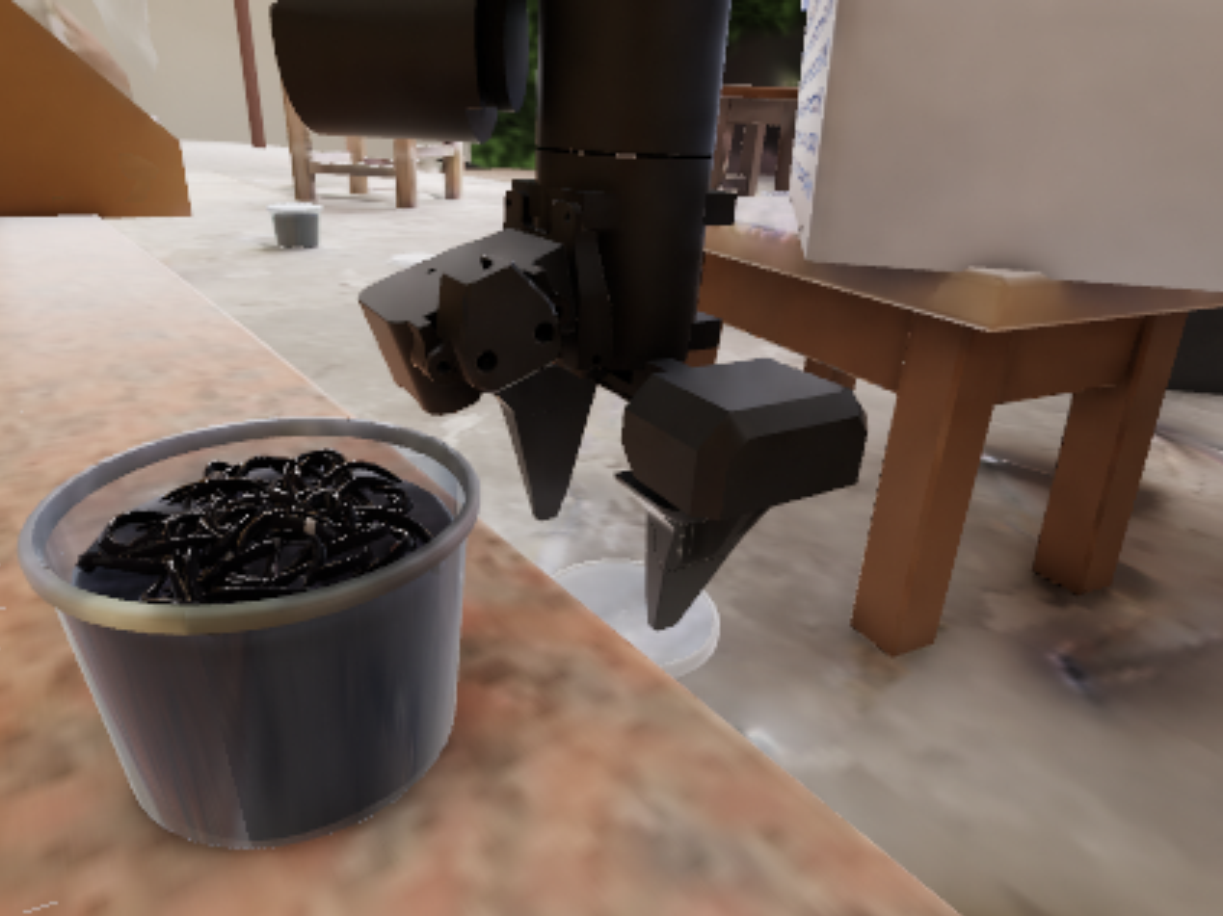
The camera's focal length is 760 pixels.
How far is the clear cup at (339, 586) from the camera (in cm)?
12.2
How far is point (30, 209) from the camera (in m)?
0.865
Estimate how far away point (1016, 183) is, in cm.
23.0
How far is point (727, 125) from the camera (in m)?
1.372
